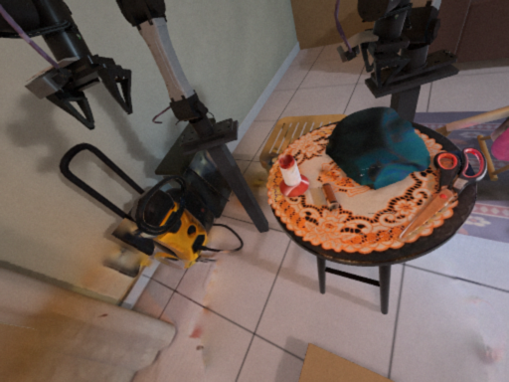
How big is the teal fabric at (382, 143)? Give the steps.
Actual size ≈ 20.0 cm
Endpoints: (336, 163), (414, 131)
Size in the image = √((414 − 336)² + (163 − 131)²) = 84 px
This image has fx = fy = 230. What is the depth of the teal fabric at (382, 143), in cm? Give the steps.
Depth = focal length × actual size ÷ size in the image = 230 × 20.0 ÷ 84 = 54.8 cm
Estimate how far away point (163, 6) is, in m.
0.577
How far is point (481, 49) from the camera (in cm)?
142.2
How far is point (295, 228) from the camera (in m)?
0.498
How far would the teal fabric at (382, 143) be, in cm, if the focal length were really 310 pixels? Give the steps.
Depth = focal length × actual size ÷ size in the image = 310 × 20.0 ÷ 84 = 73.8 cm
